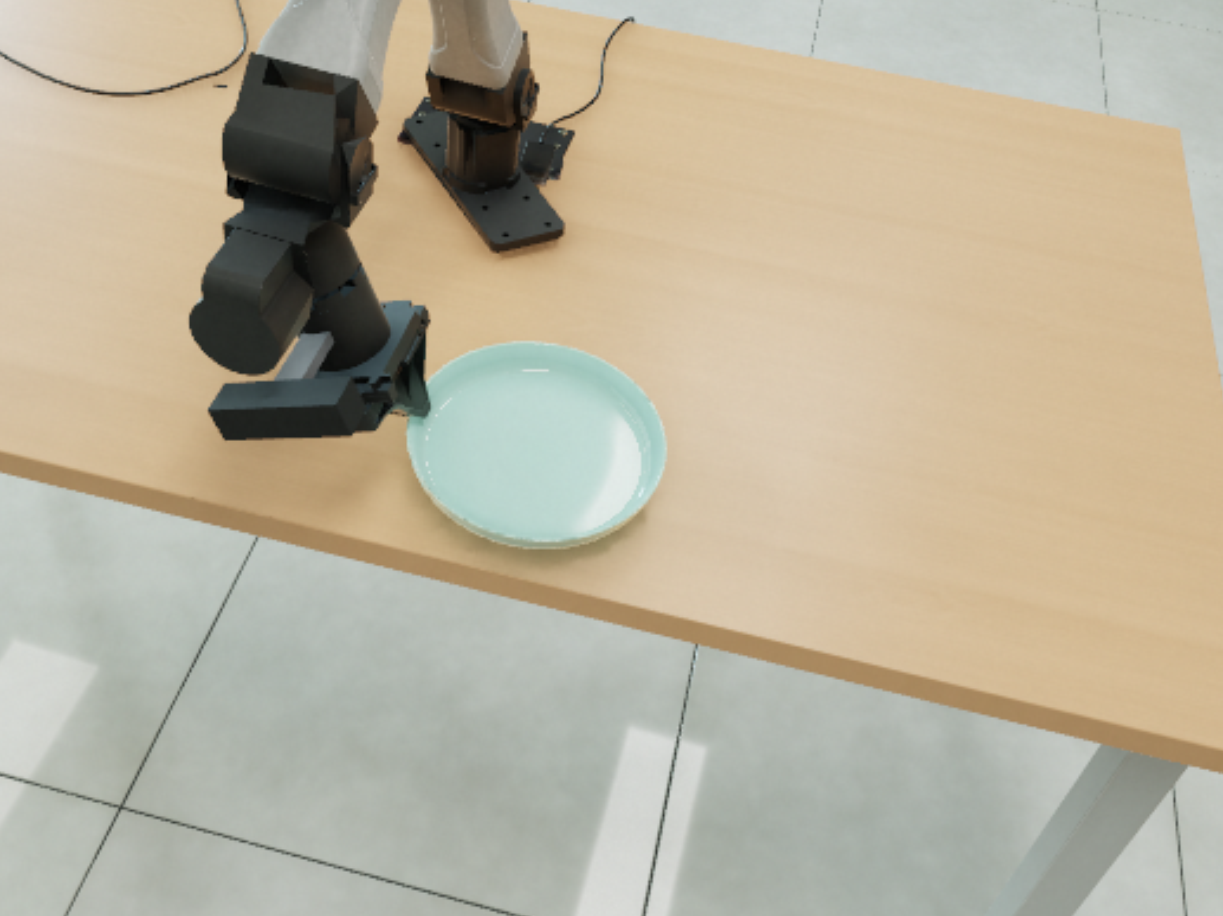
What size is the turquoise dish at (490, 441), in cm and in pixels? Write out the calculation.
Physical size ≈ 18.3 cm
Edges: (407, 444), (667, 444)
Size in the image = 667 − 407 = 260 px
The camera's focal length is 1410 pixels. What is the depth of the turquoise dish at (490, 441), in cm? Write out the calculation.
Depth = focal length × physical size / size in the image = 1410 × 18.3 / 260 = 99.2 cm
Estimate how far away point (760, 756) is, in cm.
170.6
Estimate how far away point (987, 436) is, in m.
1.076
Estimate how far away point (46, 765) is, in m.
1.624
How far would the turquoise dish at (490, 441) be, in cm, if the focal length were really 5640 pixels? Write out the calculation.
Depth = focal length × physical size / size in the image = 5640 × 18.3 / 260 = 397.0 cm
